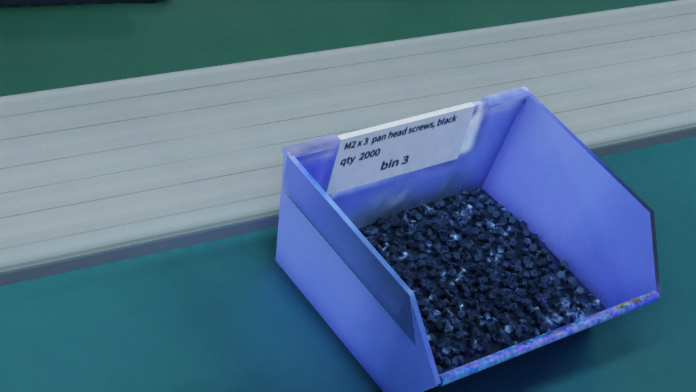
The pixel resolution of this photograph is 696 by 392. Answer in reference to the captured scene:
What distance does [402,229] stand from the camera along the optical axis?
550 mm

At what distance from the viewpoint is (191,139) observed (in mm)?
566

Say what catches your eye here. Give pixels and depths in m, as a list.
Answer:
- blue screw bin (537, 162): 0.566 m

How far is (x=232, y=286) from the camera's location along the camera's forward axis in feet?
1.71

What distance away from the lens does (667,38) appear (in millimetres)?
719

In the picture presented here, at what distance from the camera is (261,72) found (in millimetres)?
609

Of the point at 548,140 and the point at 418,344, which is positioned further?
the point at 548,140

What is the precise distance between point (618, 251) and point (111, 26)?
24.7cm

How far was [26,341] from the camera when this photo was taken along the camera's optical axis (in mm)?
477

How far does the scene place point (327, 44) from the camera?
69.1 centimetres

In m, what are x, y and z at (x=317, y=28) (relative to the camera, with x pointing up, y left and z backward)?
(0.077, 0.014, -0.699)

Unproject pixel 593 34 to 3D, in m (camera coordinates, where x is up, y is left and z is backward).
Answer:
(0.075, -0.114, -0.703)

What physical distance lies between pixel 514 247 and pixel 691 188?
0.390 feet

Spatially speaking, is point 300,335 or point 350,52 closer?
point 300,335

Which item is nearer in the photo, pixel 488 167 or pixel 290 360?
pixel 290 360

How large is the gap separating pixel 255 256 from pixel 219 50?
157mm

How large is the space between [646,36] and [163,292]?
12.13 inches

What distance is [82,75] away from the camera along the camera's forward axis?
62.5 cm
